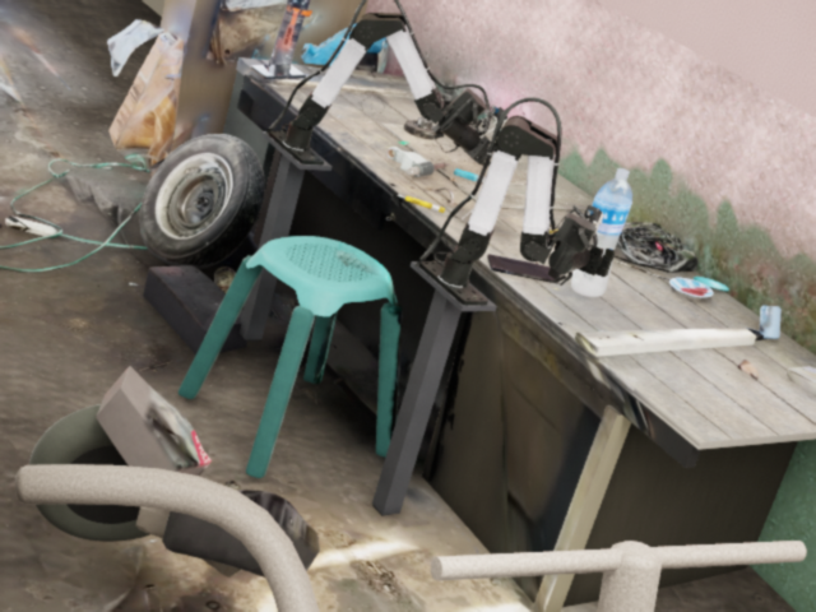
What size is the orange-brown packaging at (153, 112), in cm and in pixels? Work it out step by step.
Actual size ≈ 39.0 cm
Endpoints: (129, 161), (183, 53)
Size in the image = √((183 - 129)² + (161 - 53)²) = 121 px
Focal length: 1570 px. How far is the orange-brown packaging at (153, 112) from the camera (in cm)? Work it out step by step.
Distance = focal length × actual size / size in the image = 1570 × 39.0 / 121 = 506.0 cm
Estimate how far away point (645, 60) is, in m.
4.246
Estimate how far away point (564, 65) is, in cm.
451.8
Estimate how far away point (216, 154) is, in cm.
469.2
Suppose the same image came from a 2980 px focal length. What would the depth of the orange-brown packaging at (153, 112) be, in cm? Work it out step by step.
Distance = focal length × actual size / size in the image = 2980 × 39.0 / 121 = 960.5 cm
